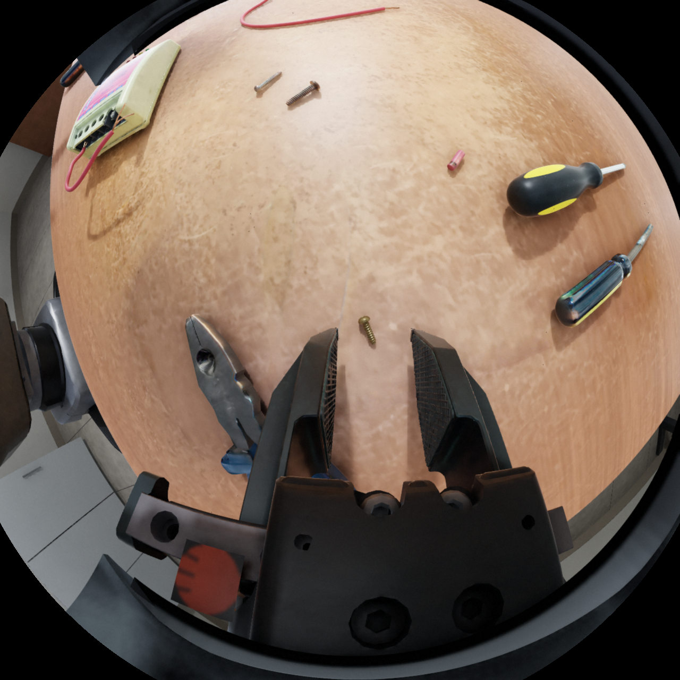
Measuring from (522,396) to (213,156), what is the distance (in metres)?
0.22

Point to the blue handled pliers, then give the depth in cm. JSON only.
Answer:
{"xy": [234, 390], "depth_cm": 11.2}

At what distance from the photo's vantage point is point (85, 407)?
18.7cm

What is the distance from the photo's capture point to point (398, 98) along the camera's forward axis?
0.345ft

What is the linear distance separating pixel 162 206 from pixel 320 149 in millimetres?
99

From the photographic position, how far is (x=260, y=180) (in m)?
0.12

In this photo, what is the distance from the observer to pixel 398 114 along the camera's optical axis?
0.11 m

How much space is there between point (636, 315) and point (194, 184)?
310mm

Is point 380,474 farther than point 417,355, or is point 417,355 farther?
point 380,474

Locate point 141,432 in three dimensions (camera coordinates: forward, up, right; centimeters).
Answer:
(13.9, -6.3, -13.7)

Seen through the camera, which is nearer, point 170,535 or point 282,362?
point 170,535

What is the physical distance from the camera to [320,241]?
4.66 inches

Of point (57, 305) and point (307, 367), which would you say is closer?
point (307, 367)

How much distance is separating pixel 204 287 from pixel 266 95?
12.5 centimetres

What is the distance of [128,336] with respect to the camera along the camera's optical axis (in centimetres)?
13.2

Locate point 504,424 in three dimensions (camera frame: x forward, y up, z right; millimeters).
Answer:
(123, -47, 91)

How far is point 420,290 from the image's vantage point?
11.8 centimetres

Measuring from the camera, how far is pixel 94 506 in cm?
83.6
